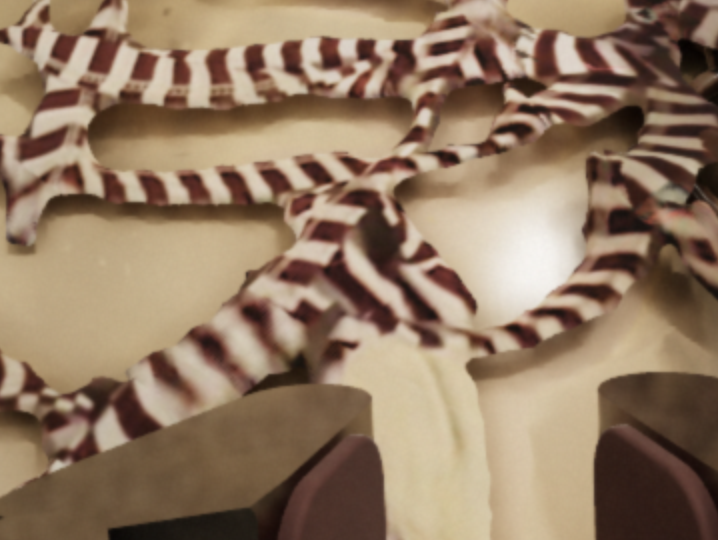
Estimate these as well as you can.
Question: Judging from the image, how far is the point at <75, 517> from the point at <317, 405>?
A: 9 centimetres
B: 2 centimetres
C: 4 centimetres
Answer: C

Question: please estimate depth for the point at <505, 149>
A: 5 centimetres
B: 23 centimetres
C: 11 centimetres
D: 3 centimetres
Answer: B

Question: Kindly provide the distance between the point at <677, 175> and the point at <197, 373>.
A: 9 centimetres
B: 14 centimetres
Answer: B

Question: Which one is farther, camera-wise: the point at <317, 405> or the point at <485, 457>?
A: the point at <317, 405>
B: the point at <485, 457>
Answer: B

